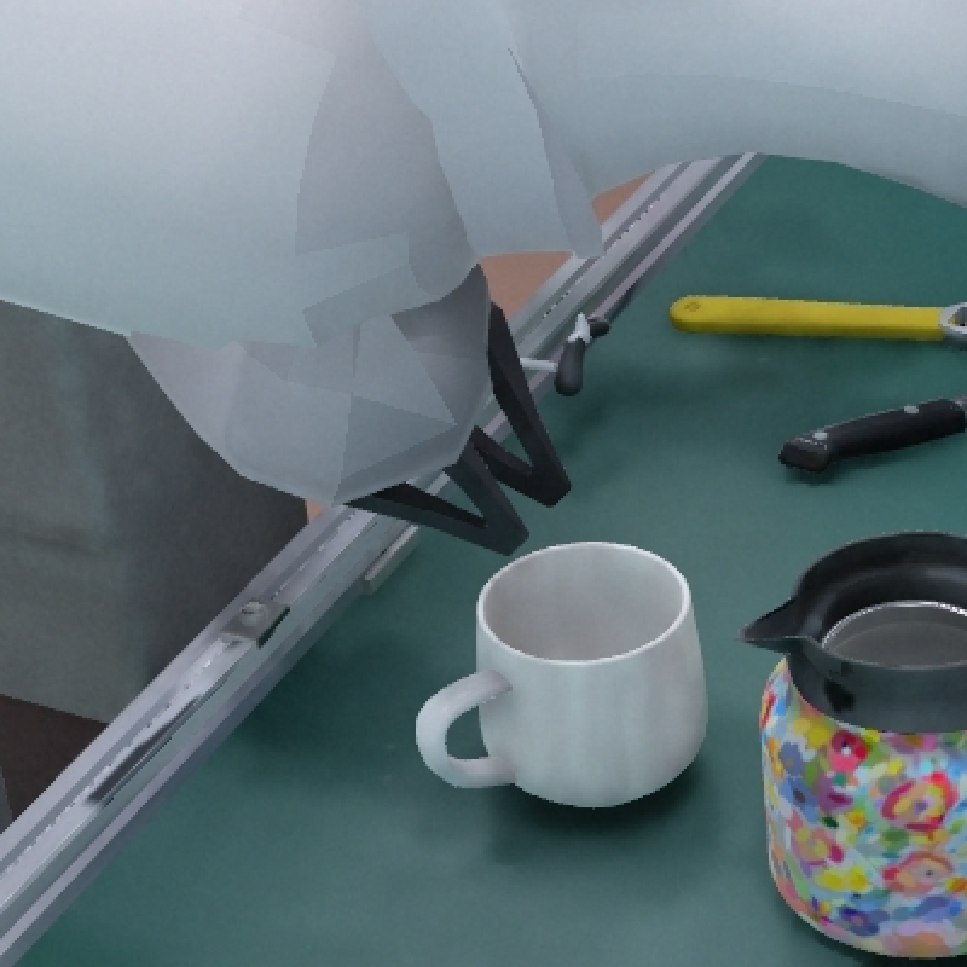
<question>How broad is the white mug at (564, 646)? Use a full sentence.</question>
<answer>For the white mug at (564, 646), the width is 9.3 centimeters.</answer>
<question>Given the floral pot at (936, 815) and the white mug at (564, 646), return the one farther from the camera. Use a full sentence.</question>
<answer>Of the pair the floral pot at (936, 815) and the white mug at (564, 646), the one farther out is the white mug.</answer>
